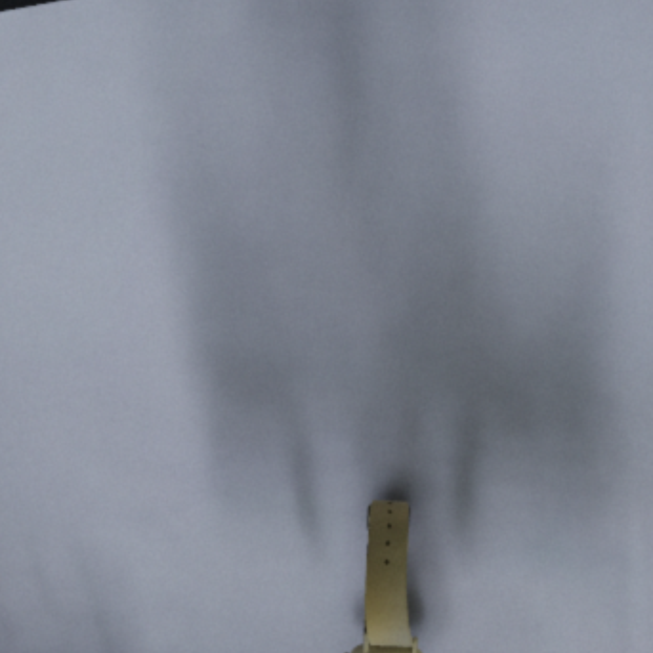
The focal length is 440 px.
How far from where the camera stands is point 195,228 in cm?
18.3

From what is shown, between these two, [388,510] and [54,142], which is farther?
[54,142]

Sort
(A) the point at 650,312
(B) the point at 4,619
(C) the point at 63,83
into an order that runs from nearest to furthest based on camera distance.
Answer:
(A) the point at 650,312 < (C) the point at 63,83 < (B) the point at 4,619

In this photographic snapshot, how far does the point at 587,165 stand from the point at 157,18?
0.537 ft

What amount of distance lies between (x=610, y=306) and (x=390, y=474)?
114 millimetres

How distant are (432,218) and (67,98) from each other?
14.1 cm

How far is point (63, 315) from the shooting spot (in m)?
0.196

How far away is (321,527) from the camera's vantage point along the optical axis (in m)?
0.192

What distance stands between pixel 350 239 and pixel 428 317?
44 mm

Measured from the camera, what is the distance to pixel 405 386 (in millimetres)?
178

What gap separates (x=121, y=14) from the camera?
0.579 feet

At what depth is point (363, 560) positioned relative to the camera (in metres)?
0.191

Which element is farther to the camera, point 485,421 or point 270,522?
point 270,522

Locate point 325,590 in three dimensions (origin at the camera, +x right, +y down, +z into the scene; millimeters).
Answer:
(3, 124, 196)

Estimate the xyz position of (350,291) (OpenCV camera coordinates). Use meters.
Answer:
(0.013, -0.012, 0.176)

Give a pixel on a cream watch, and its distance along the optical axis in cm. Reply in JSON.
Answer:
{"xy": [388, 529], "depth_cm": 15.3}

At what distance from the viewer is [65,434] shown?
203 mm

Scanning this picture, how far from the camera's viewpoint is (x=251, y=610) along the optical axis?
20.3cm
